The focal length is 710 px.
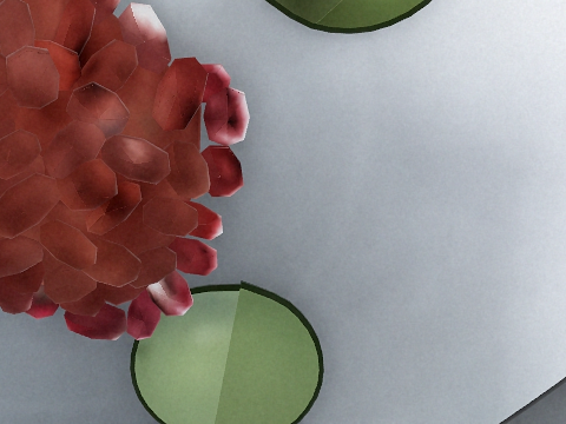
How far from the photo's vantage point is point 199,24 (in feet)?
0.353

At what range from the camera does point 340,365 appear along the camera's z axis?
134mm

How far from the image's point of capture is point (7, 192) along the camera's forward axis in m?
0.092

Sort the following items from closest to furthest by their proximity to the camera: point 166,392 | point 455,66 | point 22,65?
point 22,65, point 455,66, point 166,392

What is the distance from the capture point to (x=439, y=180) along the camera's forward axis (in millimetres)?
121

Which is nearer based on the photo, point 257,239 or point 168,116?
point 168,116

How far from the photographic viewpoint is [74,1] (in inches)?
3.72

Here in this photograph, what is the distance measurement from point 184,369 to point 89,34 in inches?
2.55

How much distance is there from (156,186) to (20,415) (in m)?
0.059

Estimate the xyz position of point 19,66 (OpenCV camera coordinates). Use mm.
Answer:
(-32, -18, 86)

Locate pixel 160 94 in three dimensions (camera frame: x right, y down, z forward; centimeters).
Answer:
(-1.7, -1.7, 10.1)

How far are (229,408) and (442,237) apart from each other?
5.1cm

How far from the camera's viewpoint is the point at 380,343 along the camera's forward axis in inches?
5.21

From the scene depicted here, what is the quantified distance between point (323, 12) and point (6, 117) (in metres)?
0.048

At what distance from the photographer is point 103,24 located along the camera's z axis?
10.0 centimetres

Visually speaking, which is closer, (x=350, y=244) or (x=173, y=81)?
(x=173, y=81)

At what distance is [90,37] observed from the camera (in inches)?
3.89

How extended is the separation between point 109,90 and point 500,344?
0.082 metres

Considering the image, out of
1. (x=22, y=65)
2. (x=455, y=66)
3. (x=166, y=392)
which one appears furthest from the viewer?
(x=166, y=392)

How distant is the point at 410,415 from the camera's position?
13.5 cm

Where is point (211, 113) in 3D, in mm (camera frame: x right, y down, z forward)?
(-11, -15, 106)

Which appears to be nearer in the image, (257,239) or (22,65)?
(22,65)
